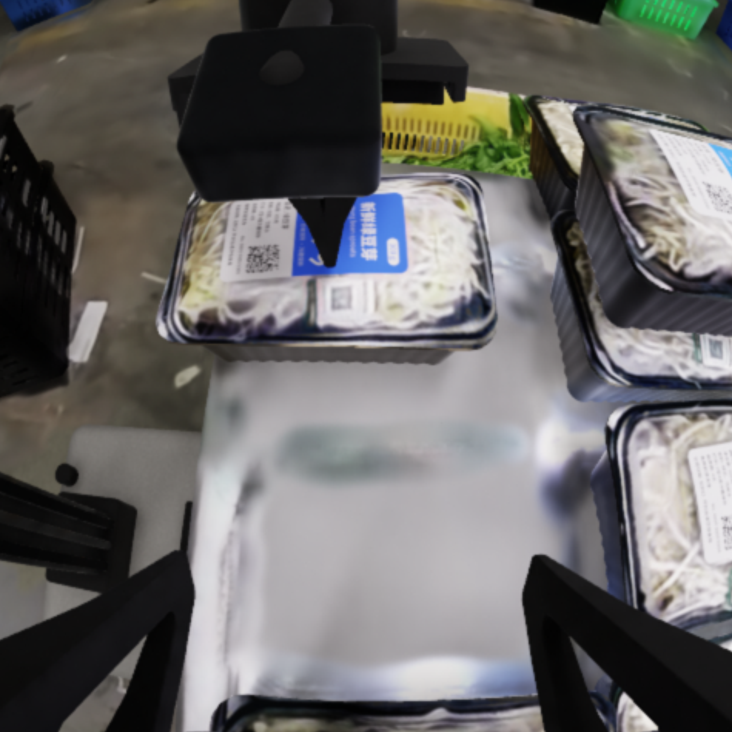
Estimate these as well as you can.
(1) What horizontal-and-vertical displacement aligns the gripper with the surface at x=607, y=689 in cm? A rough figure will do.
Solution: right: 13, then down: 14
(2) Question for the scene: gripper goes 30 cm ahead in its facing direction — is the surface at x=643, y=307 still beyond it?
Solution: No.
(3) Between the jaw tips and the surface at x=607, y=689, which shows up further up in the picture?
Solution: The jaw tips.
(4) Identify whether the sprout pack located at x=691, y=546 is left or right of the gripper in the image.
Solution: right
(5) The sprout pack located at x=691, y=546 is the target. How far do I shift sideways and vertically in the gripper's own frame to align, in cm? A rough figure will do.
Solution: right: 17, then down: 6
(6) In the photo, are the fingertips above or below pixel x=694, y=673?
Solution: Above.
